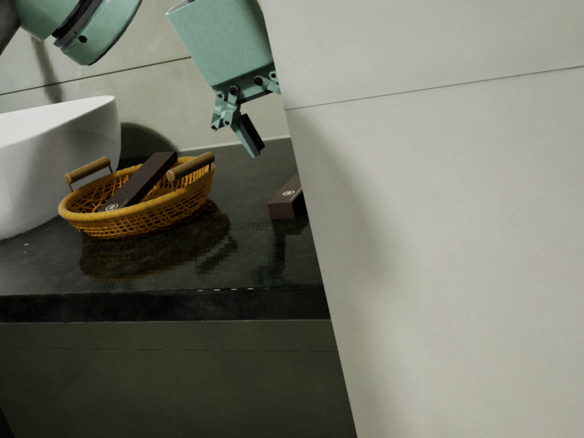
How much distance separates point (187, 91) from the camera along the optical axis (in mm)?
1061

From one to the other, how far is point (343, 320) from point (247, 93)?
312 mm

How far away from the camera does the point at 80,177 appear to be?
0.82 m

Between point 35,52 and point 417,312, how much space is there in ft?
3.10

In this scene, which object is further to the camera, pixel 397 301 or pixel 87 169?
pixel 87 169

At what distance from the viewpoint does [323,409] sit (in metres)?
1.27

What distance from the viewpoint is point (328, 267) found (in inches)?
19.27

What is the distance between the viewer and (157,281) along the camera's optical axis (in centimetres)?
60.5

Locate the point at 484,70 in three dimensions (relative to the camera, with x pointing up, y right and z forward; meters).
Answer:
(0.095, 0.123, 0.390)

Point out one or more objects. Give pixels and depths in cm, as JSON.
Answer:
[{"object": "wicker basket", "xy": [185, 184], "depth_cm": 86.6}, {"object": "dark brown box", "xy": [146, 178], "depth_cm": 81.9}]

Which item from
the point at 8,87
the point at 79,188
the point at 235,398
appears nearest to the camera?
the point at 79,188

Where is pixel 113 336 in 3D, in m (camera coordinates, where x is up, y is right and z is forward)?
(-0.270, -0.408, 1.378)

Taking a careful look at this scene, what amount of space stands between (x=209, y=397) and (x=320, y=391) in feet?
0.89

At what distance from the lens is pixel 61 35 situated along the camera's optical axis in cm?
35.4

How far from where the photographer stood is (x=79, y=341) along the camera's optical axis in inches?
55.91

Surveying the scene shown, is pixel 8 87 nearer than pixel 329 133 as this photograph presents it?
No

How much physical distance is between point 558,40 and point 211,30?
384 millimetres

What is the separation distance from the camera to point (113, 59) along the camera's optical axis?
3.541 feet
